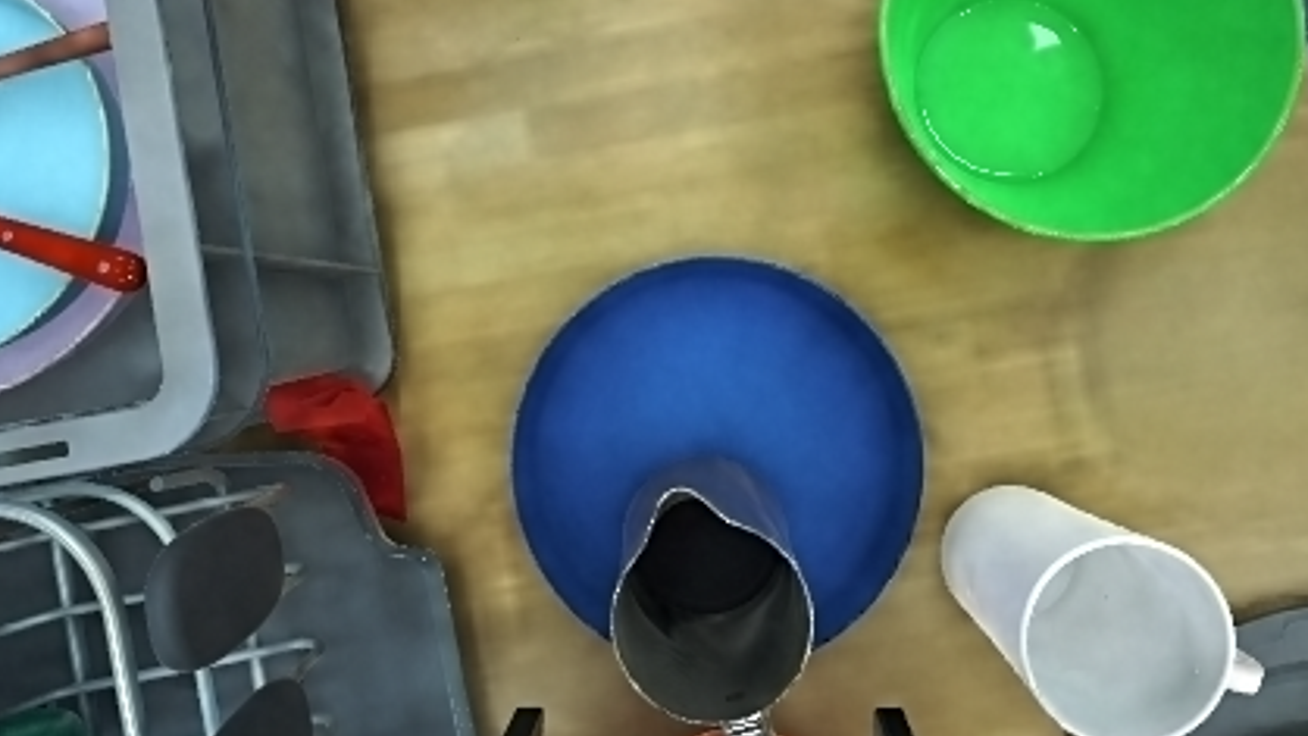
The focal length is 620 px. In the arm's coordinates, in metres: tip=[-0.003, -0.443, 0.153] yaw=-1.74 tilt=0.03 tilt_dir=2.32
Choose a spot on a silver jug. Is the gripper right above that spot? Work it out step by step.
Silver jug: at (730, 568)
Where the gripper would land: (703, 552)
Error right in the image ≈ 0.013 m
Error up in the image ≈ -0.008 m
Image right, in the arm's axes = (cos(yaw), sin(yaw)) = (cos(-1.74), sin(-1.74)) = (-0.168, -0.986)
Image up, in the arm's axes = (-sin(yaw), cos(yaw)) = (0.986, -0.168)
Move = error right * image right + error up * image up = 0.013 * (-0.168, -0.986) + (-0.008) * (0.986, -0.168) = (-0.010, -0.011) m
Target = tip + move = (-0.003, -0.443) + (-0.010, -0.011) = (-0.013, -0.454) m
Length of the move = sqrt((-0.010)^2 + (-0.011)^2) = 0.015 m
Lined up (within 0.02 m)? 0.015 < 0.02, so yes
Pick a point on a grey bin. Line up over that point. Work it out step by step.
Grey bin: at (289, 170)
Where the gripper would land: (703, 552)
Error right in the image ≈ -0.175 m
Error up in the image ≈ 0.173 m
Image right, in the arm's axes = (cos(yaw), sin(yaw)) = (cos(-1.74), sin(-1.74)) = (-0.168, -0.986)
Image up, in the arm's axes = (-sin(yaw), cos(yaw)) = (0.986, -0.168)
Move = error right * image right + error up * image up = -0.175 * (-0.168, -0.986) + 0.173 * (0.986, -0.168) = (0.200, 0.143) m
Target = tip + move = (-0.003, -0.443) + (0.200, 0.143) = (0.197, -0.300) m
Length of the move = sqrt(0.200^2 + 0.143^2) = 0.246 m
Lined up already (within 0.02 m)? 0.246 >= 0.02, so no
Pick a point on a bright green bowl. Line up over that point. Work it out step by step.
Bright green bowl: at (1106, 98)
Where the gripper would land: (703, 552)
Error right in the image ≈ 0.190 m
Error up in the image ≈ 0.212 m
Image right, in the arm's axes = (cos(yaw), sin(yaw)) = (cos(-1.74), sin(-1.74)) = (-0.168, -0.986)
Image up, in the arm's axes = (-sin(yaw), cos(yaw)) = (0.986, -0.168)
Move = error right * image right + error up * image up = 0.190 * (-0.168, -0.986) + 0.212 * (0.986, -0.168) = (0.177, -0.223) m
Target = tip + move = (-0.003, -0.443) + (0.177, -0.223) = (0.174, -0.666) m
Length of the move = sqrt(0.177^2 + (-0.223)^2) = 0.285 m
Lined up already (within 0.02 m)? 0.285 >= 0.02, so no
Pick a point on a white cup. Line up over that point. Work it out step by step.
White cup: at (1131, 637)
Where the gripper would land: (703, 552)
Error right in the image ≈ 0.170 m
Error up in the image ≈ -0.018 m
Image right, in the arm's axes = (cos(yaw), sin(yaw)) = (cos(-1.74), sin(-1.74)) = (-0.168, -0.986)
Image up, in the arm's axes = (-sin(yaw), cos(yaw)) = (0.986, -0.168)
Move = error right * image right + error up * image up = 0.170 * (-0.168, -0.986) + (-0.018) * (0.986, -0.168) = (-0.046, -0.165) m
Target = tip + move = (-0.003, -0.443) + (-0.046, -0.165) = (-0.049, -0.608) m
Length of the move = sqrt((-0.046)^2 + (-0.165)^2) = 0.171 m
Lined up already (within 0.02 m)? 0.171 >= 0.02, so no
